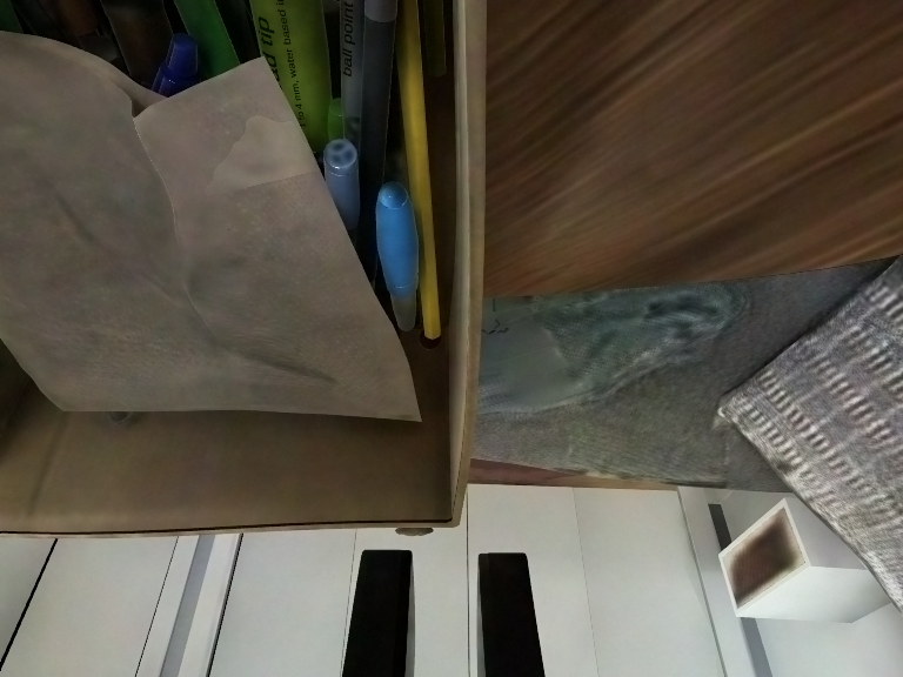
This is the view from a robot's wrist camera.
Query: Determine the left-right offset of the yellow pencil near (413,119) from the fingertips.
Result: Left by 0.9 cm
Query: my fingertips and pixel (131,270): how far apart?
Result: Approx. 13.9 cm
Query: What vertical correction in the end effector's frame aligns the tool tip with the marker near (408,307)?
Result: Down by 1.7 cm
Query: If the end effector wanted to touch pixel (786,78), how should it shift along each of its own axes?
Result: Right by 11.1 cm, then up by 5.3 cm, then forward by 16.0 cm
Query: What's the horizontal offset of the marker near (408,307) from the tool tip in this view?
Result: Left by 1.4 cm
